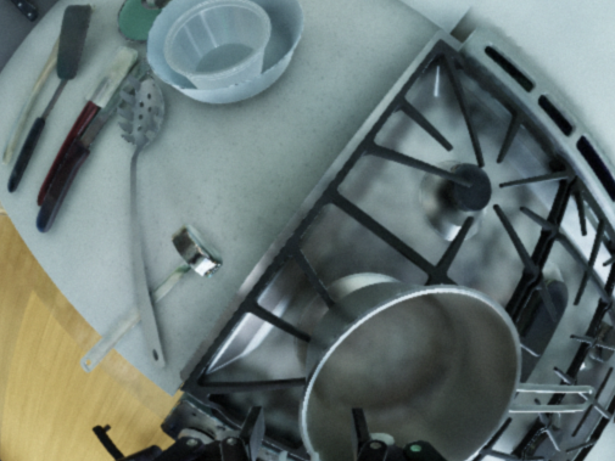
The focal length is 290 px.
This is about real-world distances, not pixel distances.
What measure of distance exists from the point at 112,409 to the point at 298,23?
1788mm

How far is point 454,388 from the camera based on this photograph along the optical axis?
23.6cm

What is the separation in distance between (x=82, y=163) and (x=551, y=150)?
62.3cm

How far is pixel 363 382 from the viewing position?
26.1cm

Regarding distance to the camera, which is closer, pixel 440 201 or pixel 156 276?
pixel 156 276

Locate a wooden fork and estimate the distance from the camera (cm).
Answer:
(20,125), 28.7 cm

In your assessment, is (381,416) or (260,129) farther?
(260,129)

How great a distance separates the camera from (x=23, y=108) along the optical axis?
28.7 cm

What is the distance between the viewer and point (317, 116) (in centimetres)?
32.0

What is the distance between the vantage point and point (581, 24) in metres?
0.176

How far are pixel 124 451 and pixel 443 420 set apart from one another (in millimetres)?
1833

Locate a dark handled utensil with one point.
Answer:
[57, 190]

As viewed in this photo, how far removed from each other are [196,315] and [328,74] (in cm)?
32.2

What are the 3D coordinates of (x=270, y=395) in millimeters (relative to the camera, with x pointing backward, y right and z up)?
(-318, -46, -202)

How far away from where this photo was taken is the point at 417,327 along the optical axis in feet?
0.871

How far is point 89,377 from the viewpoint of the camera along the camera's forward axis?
1124 mm

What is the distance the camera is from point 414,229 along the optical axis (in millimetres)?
354

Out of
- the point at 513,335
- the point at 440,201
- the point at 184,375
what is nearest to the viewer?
the point at 513,335

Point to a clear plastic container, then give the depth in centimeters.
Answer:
[240,32], 29.5 centimeters

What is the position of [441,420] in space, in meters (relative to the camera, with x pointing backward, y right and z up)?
(-0.219, 0.124, -0.182)
